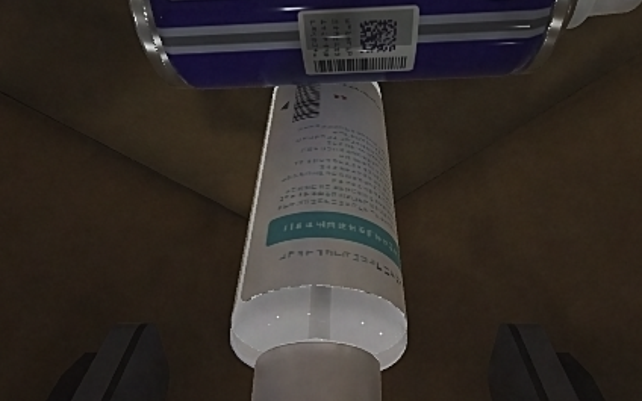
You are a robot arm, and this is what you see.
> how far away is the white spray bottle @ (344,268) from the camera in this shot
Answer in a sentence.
Seen from the camera, the white spray bottle @ (344,268) lies at a depth of 3.5 inches.
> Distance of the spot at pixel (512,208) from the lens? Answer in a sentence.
The spot at pixel (512,208) appears at a camera distance of 5.9 inches.
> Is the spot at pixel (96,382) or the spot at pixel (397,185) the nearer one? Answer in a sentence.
In the depth comparison of the spot at pixel (96,382) and the spot at pixel (397,185), the closer one is the spot at pixel (96,382).
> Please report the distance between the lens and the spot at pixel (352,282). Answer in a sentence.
The distance between the lens and the spot at pixel (352,282) is 3.5 inches.
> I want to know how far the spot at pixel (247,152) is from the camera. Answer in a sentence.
Seen from the camera, the spot at pixel (247,152) lies at a depth of 7.1 inches.
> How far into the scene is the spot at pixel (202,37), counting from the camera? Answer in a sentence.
From the viewpoint of this photo, the spot at pixel (202,37) is 3.6 inches away.
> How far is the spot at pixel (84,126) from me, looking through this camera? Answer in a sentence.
Seen from the camera, the spot at pixel (84,126) lies at a depth of 6.8 inches.
